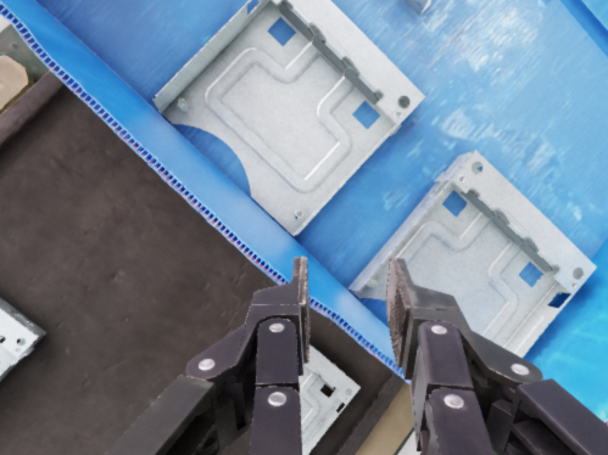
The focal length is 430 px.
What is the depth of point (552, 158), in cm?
30.1
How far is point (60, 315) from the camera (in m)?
0.423
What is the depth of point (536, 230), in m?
0.274
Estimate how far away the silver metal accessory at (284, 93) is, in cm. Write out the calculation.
Actual size ~ 11.6 cm
Edge pixels: (219, 30), (359, 166)
Size in the image = sqrt((359 - 219)**2 + (166 - 30)**2) = 195 px
Depth = focal length * actual size / size in the image = 430 * 11.6 / 195 = 25.6 cm
